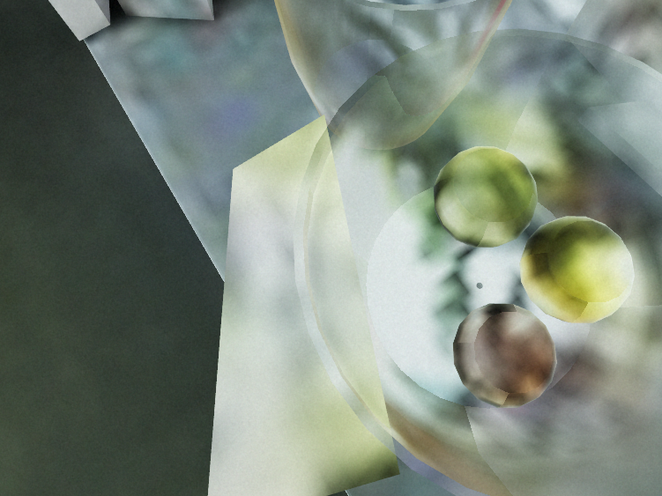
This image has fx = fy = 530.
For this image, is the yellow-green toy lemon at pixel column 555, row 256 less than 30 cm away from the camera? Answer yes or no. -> Yes.
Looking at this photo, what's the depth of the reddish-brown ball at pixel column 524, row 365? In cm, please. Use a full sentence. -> Relative to the camera, the reddish-brown ball at pixel column 524, row 365 sits at a depth of 17 cm.
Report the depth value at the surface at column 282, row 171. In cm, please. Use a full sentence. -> The surface at column 282, row 171 is at a depth of 15 cm.
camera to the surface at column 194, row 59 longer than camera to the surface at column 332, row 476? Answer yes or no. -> Yes.
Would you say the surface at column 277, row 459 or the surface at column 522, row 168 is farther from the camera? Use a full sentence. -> Of the surface at column 277, row 459 and the surface at column 522, row 168, the more remote from the camera is the surface at column 522, row 168.
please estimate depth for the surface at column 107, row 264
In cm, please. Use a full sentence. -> Along the camera's viewing axis, the surface at column 107, row 264 is 38 cm out.
